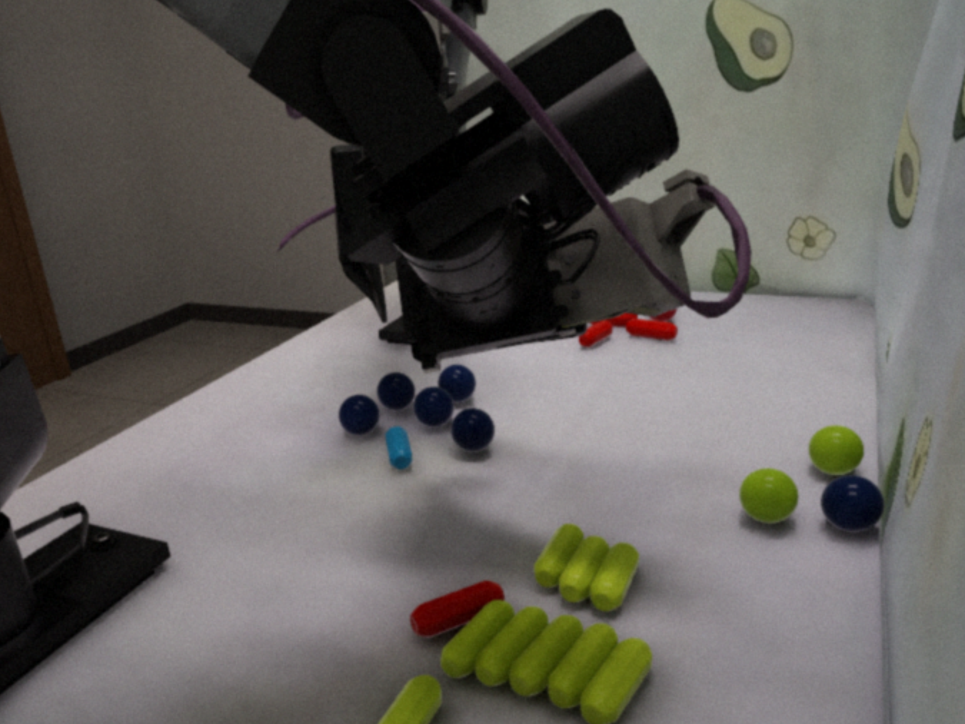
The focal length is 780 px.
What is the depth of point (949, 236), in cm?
41.3
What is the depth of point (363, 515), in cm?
52.7
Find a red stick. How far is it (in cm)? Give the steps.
Position in the image: (449, 607)
Edges: (411, 625), (502, 591)
Size in the image = √((502 - 411)² + (625 - 591)²) = 97 px
True size ≈ 5.2 cm
Depth = focal length · true size / size in the image = 780 · 5.2 / 97 = 41.8 cm
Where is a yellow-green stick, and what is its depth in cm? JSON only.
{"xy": [612, 565], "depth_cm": 42.8}
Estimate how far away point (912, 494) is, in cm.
40.3
